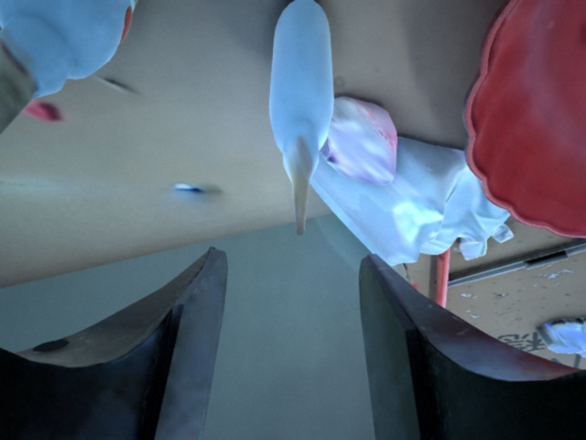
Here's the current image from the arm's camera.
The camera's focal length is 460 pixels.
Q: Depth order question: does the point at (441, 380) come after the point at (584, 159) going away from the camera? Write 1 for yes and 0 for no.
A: 0
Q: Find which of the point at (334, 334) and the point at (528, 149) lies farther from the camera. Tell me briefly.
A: The point at (334, 334), I'd say.
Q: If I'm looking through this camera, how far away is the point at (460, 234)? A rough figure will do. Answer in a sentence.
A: I'd say 0.31 metres.
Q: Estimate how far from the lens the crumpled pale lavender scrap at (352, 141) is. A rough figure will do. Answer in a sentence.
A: Its depth is about 0.24 metres.
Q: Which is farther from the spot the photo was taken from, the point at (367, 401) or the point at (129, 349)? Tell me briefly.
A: The point at (367, 401), I'd say.
